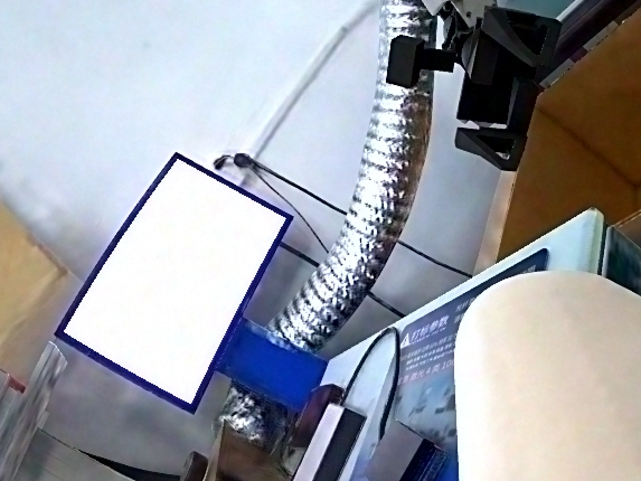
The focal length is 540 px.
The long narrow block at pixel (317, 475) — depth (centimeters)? It's about 64.4 cm away.
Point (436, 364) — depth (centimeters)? It's about 56.0 cm away.
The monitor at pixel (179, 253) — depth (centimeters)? It's about 97.4 cm away.
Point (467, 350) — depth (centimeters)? It's about 18.4 cm away.
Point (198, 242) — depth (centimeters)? It's about 99.4 cm away.
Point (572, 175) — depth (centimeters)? It's about 93.4 cm away.
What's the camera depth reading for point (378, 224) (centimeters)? It's about 97.4 cm away.
